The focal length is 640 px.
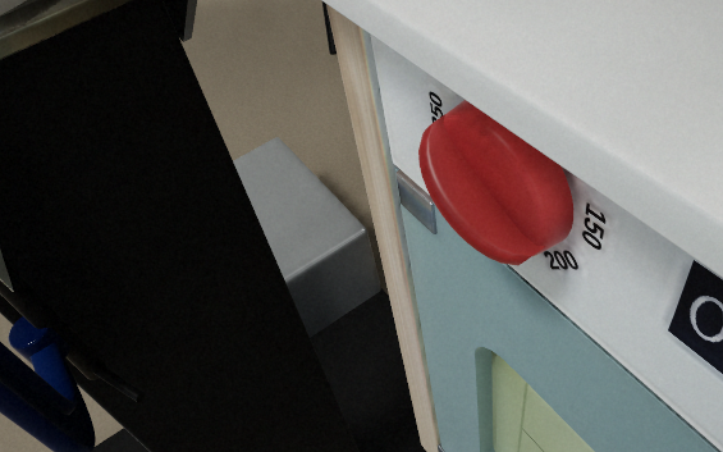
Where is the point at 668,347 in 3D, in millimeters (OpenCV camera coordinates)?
(64, 25, 133)

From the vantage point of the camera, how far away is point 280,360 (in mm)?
571

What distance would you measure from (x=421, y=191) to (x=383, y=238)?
0.198 feet

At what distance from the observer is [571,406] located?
0.192 metres

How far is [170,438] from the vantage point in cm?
54.7

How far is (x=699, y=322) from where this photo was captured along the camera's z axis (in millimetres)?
120

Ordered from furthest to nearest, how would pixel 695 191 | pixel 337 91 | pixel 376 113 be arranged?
pixel 337 91 → pixel 376 113 → pixel 695 191

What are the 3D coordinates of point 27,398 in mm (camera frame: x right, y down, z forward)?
(-155, 80, 299)

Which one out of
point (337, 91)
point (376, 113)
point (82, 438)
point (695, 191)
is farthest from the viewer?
point (337, 91)

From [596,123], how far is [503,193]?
55mm

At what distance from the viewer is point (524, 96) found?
0.089 meters

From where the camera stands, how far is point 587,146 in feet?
0.271

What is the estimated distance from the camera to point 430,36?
0.335 ft

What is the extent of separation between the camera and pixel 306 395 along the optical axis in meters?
0.631

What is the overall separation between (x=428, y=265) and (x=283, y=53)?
1.391 meters

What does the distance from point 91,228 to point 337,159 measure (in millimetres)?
904

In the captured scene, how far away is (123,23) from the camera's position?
0.318 meters

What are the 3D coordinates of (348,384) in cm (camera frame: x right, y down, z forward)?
(-1.8, 23.1, 93.6)

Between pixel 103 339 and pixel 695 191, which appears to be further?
pixel 103 339

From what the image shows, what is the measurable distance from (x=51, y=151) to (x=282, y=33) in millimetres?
1334

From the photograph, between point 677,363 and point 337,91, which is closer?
point 677,363

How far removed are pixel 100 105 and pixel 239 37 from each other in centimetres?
135.5
